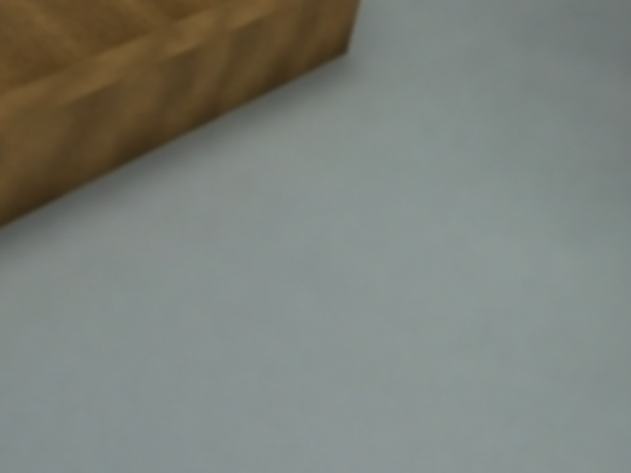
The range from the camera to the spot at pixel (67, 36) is 280 millimetres.
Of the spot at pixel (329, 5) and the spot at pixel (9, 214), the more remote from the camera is the spot at pixel (329, 5).
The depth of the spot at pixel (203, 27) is 264 millimetres.
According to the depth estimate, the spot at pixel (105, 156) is 260 millimetres from the camera.
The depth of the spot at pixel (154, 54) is 254 millimetres.
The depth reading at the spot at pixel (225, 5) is 270 millimetres.
